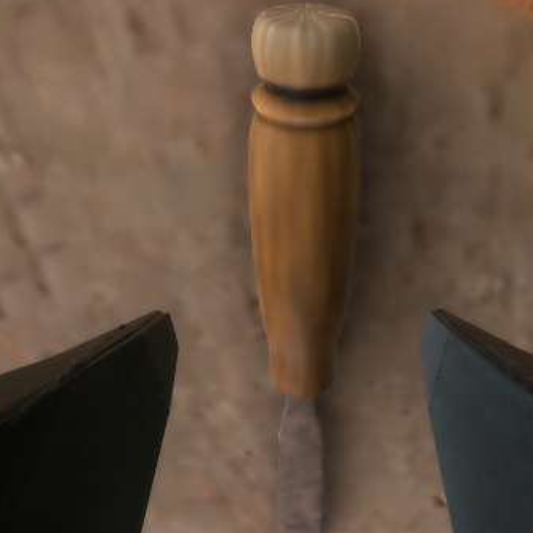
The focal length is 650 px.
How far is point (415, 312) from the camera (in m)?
0.156
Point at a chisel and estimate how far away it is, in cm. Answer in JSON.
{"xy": [319, 104], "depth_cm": 10.9}
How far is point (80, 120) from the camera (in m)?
0.130
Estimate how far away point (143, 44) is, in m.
0.123
